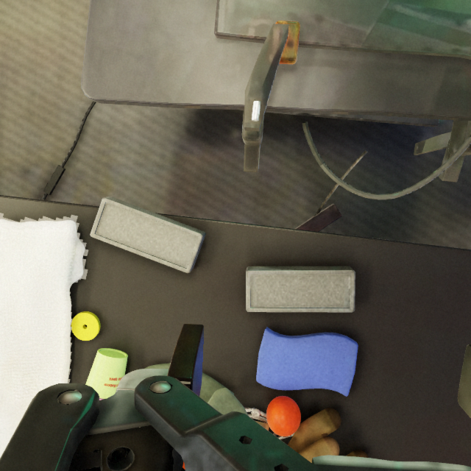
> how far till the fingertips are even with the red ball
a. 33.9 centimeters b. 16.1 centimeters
a.
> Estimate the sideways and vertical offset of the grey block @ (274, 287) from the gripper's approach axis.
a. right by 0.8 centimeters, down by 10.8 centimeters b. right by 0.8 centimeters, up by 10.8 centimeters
a.
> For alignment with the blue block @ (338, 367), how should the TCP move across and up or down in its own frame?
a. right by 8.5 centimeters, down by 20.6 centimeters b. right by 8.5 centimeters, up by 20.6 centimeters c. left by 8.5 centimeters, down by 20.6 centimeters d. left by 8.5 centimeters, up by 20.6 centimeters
a.
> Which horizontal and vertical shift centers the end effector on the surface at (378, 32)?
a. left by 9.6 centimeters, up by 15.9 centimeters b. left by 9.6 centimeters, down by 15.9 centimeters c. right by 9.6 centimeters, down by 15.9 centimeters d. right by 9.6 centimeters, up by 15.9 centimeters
d.
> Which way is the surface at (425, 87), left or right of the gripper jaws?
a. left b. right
b.
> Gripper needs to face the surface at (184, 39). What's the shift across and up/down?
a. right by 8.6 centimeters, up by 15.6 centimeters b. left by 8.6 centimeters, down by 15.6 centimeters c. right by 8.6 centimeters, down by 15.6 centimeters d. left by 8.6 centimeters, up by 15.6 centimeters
d.
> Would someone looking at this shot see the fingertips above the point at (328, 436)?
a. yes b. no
a.
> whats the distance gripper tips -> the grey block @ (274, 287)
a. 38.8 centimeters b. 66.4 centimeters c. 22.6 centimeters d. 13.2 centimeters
a.
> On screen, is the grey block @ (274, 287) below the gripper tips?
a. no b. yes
a.
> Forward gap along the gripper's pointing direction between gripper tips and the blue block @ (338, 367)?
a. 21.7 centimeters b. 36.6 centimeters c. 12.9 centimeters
b.
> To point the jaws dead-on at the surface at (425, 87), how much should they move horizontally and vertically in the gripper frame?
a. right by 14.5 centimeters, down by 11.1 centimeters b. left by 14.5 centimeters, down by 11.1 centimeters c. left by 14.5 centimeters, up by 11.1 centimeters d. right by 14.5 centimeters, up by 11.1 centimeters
d.
